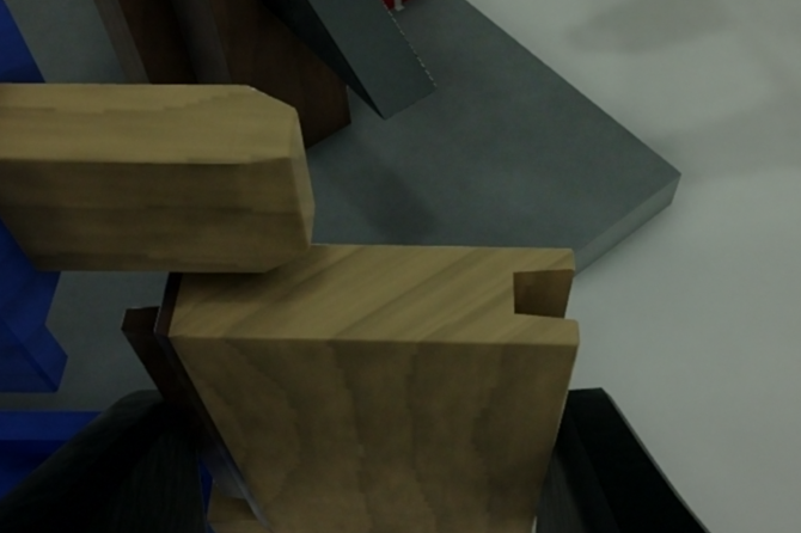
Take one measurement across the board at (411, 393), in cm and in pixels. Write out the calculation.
Actual size ≈ 3.4 cm
Edges: (157, 389), (566, 396)
Size in pixels = √((566 − 157)² + (396 − 389)²) = 409 px
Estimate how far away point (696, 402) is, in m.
0.137
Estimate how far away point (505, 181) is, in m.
0.149
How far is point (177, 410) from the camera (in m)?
0.078
